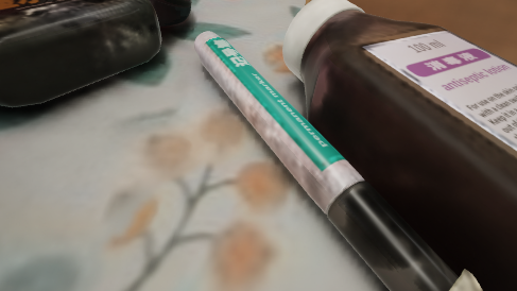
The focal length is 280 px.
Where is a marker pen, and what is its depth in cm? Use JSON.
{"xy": [229, 68], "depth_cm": 11.5}
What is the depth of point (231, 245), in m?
0.080
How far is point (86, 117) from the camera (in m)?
0.109
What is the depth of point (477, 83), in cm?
7.8
